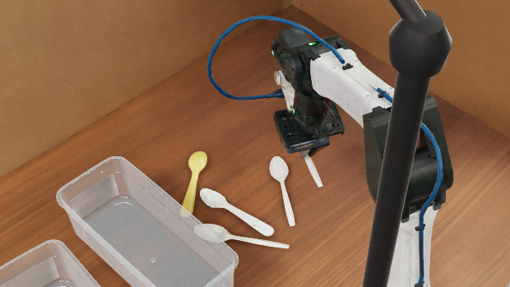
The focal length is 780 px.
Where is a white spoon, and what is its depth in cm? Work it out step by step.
Location: (209, 194)
Edge pixels: (199, 192), (273, 231)
Span in pixels = √((273 − 199)² + (231 − 192)²) = 84 px
Actual span ≈ 15.7 cm
Distance from the camera = focal length × actual span / span in pixels = 780 × 15.7 / 84 = 145.8 cm
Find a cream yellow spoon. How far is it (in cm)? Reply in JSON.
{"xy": [194, 162], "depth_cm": 145.7}
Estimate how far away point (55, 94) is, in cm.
139.9
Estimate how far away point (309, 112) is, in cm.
117.7
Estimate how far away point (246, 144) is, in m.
1.52
